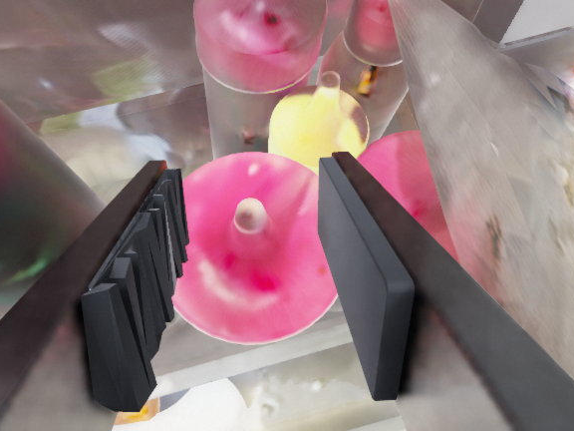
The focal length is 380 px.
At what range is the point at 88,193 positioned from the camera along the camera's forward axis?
98mm

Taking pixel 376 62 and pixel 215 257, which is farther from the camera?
pixel 376 62

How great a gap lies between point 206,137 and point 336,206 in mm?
224

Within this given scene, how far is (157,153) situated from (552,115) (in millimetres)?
235

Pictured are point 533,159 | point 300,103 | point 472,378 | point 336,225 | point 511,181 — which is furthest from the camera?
point 300,103

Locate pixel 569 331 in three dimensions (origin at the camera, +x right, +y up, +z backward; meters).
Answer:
(0.058, -0.024, -0.081)

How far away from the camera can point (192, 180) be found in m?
0.117

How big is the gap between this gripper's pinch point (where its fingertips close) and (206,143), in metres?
0.206

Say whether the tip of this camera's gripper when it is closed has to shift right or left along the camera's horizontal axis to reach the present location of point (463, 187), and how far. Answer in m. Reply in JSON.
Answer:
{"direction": "right", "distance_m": 0.044}

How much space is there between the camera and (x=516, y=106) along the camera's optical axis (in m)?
0.145

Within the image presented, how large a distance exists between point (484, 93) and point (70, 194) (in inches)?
4.85

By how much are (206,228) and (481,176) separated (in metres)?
0.071

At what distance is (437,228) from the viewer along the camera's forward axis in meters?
0.127

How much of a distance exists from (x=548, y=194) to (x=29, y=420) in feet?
0.439

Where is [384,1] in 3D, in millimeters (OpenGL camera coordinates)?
(35, 78, -141)

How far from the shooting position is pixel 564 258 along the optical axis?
9.9cm

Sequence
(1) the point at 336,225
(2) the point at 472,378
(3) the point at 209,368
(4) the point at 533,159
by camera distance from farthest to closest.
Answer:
(3) the point at 209,368
(4) the point at 533,159
(1) the point at 336,225
(2) the point at 472,378

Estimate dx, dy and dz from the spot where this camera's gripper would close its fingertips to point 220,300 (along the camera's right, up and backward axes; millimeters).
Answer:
(-10, -27, -17)

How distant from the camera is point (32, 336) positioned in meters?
0.034

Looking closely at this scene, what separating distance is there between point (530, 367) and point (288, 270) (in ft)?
0.253

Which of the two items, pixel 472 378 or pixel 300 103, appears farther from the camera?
pixel 300 103

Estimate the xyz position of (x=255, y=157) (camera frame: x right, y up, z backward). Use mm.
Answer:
(-10, 18, -120)

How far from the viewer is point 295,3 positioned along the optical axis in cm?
14.0

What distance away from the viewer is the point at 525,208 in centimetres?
9.8

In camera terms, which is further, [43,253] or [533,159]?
[533,159]

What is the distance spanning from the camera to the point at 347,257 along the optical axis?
0.061 metres

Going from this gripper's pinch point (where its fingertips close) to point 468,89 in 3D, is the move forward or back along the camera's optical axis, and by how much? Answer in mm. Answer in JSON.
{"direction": "forward", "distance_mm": 26}
